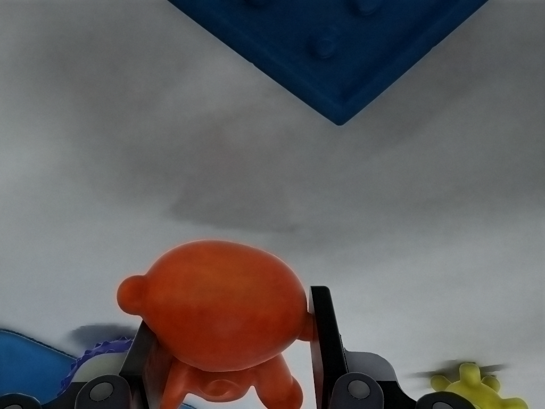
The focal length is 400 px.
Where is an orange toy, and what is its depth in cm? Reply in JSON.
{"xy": [248, 315], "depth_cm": 10.7}
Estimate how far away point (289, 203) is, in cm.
20.0
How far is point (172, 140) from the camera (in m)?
0.174
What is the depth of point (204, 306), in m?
0.104
